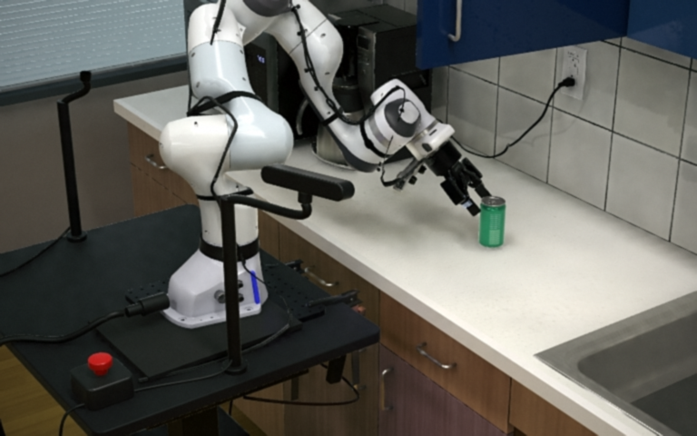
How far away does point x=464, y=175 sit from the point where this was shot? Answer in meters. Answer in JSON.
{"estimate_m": 2.69}
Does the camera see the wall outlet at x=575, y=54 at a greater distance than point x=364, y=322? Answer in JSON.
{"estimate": true}
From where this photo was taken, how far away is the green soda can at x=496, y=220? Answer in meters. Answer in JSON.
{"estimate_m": 2.69}
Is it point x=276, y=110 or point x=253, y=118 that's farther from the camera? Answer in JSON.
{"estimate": "point x=276, y=110"}
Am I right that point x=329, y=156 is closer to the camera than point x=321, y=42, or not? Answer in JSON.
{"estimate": false}
